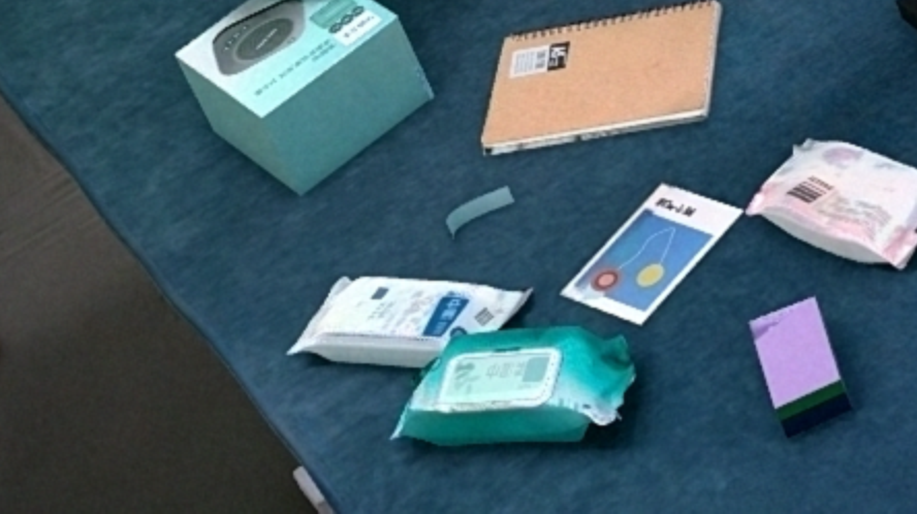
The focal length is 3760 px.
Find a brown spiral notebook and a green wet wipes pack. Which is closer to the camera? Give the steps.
Brown spiral notebook: pixel (641, 58), depth ≈ 343.3 cm
Green wet wipes pack: pixel (527, 372), depth ≈ 309.1 cm
Depths: 309.1 < 343.3
Closer: green wet wipes pack
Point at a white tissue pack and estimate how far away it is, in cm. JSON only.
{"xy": [860, 211], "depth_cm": 313.1}
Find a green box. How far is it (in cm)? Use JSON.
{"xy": [360, 67], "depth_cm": 345.0}
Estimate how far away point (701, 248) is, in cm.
321.6
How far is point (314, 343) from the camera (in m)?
3.257
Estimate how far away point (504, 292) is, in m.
3.241
